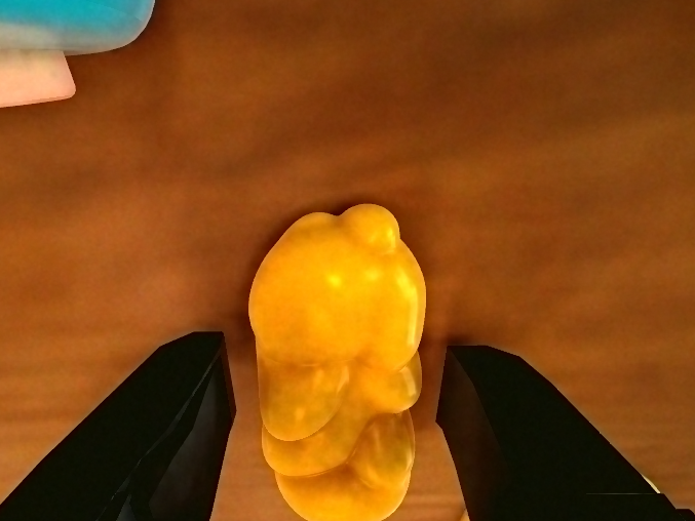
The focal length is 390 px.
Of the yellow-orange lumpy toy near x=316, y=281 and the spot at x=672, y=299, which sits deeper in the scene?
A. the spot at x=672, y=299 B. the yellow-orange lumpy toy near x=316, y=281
A. the spot at x=672, y=299
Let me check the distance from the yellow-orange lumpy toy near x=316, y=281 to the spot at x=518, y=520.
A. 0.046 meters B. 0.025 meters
A. 0.046 meters
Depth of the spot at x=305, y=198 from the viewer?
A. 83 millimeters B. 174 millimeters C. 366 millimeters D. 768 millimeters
A. 83 millimeters
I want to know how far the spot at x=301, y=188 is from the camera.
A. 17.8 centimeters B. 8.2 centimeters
B. 8.2 centimeters
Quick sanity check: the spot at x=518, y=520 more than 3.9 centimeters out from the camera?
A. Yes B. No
A. Yes
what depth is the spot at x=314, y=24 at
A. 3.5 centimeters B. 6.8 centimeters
B. 6.8 centimeters
